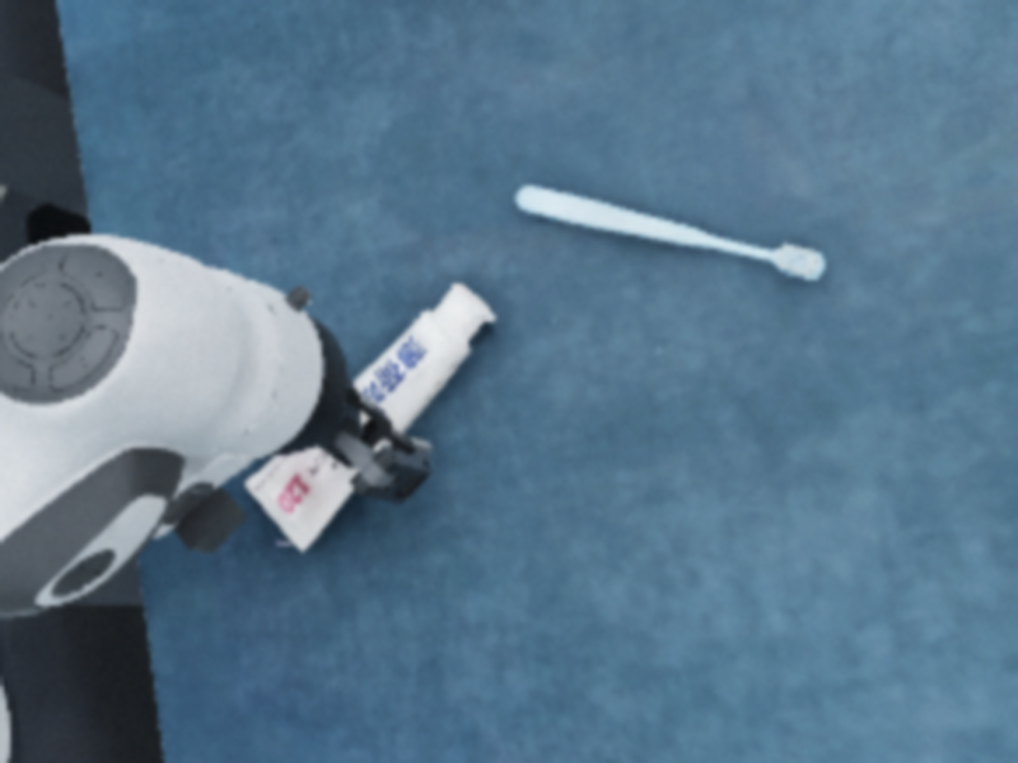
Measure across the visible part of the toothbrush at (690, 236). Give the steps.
Actual size ≈ 18.5 cm
Endpoints: (518, 195), (825, 269)
Size in the image = √((825 − 518)² + (269 − 195)²) = 316 px
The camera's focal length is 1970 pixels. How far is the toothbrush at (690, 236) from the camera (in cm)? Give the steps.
Depth = focal length × actual size / size in the image = 1970 × 18.5 / 316 = 115.3 cm
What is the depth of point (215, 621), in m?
1.153
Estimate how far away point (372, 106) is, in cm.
118.4
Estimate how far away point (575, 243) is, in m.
1.137
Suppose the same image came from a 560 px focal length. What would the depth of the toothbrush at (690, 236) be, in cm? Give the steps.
Depth = focal length × actual size / size in the image = 560 × 18.5 / 316 = 32.8 cm
